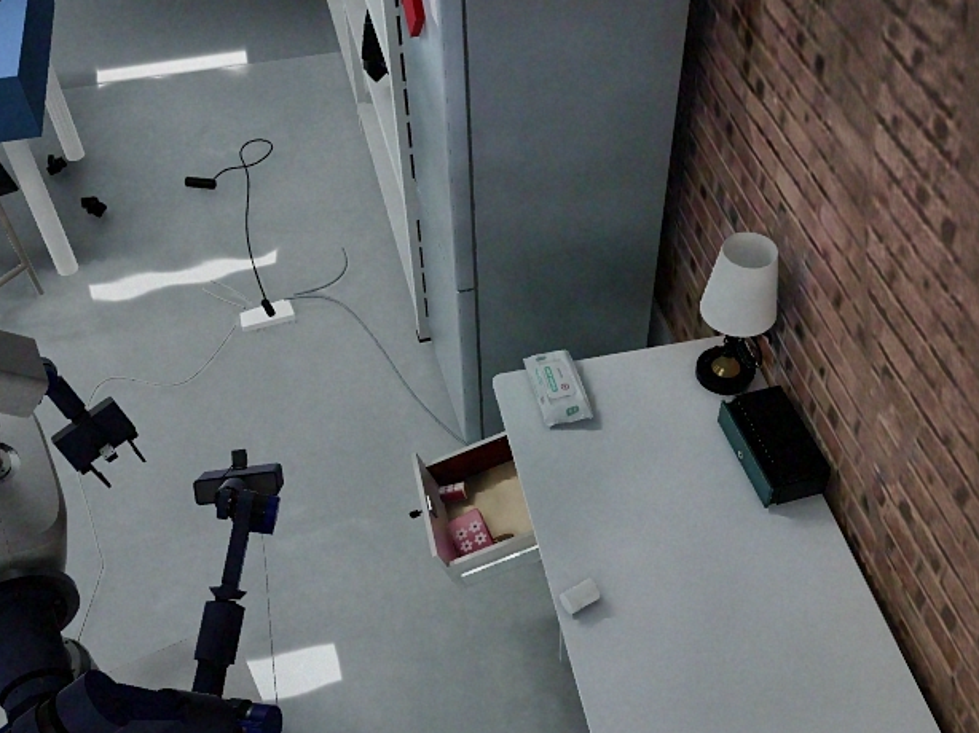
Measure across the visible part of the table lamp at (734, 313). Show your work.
True span ~ 15.8 cm
Edges: (700, 311), (776, 316)
Span in pixels = sqrt((776 - 700)**2 + (316 - 311)**2) = 76 px
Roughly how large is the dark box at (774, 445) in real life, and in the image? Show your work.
True span ~ 25.4 cm
Edges: (746, 393), (803, 498)
Span in pixels = sqrt((803 - 746)**2 + (498 - 393)**2) = 119 px
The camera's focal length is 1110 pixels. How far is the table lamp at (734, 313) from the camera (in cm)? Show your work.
Distance = focal length * true span / span in pixels = 1110 * 15.8 / 76 = 230.8 cm
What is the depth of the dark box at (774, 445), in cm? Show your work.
Distance = focal length * true span / span in pixels = 1110 * 25.4 / 119 = 236.9 cm
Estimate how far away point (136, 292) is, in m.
3.798
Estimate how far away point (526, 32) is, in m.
2.319
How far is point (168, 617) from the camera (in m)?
2.967
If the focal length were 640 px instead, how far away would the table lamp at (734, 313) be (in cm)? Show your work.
Distance = focal length * true span / span in pixels = 640 * 15.8 / 76 = 133.1 cm
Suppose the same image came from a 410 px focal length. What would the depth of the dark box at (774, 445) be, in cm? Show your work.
Distance = focal length * true span / span in pixels = 410 * 25.4 / 119 = 87.5 cm
